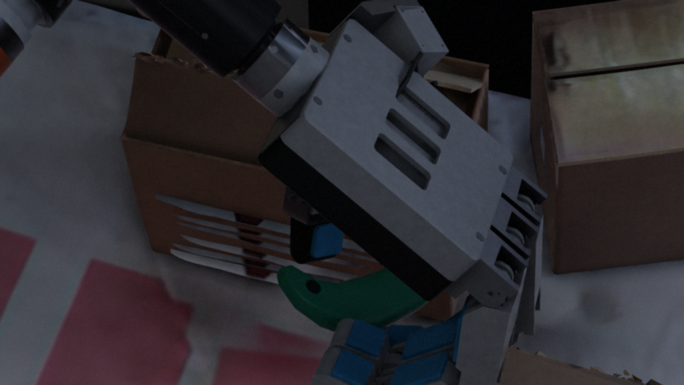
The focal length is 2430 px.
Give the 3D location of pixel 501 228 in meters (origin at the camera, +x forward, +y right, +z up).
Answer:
(1.210, 0.079, -0.018)

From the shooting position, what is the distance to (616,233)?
1566 millimetres

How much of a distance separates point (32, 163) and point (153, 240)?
0.392 ft

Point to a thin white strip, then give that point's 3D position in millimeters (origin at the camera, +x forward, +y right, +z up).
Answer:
[278, 260], at (1582, -42, -44)

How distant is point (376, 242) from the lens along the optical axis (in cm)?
118.2

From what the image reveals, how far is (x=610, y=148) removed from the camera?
148.4 centimetres

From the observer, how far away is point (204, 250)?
5.268 ft

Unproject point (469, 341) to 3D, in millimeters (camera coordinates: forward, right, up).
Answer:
(1209, 63, -74)

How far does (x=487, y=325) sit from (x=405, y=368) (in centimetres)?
6.8

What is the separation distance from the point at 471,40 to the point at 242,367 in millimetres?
374

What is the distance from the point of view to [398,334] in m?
1.31

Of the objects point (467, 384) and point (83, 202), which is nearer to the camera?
point (467, 384)

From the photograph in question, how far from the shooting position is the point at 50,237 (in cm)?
164.5

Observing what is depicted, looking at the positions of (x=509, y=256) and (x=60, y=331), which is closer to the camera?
(x=509, y=256)

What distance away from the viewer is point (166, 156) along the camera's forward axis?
1509 millimetres

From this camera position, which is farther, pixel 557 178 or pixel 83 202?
pixel 83 202

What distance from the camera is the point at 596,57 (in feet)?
4.95

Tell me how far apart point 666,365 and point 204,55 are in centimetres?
51.0
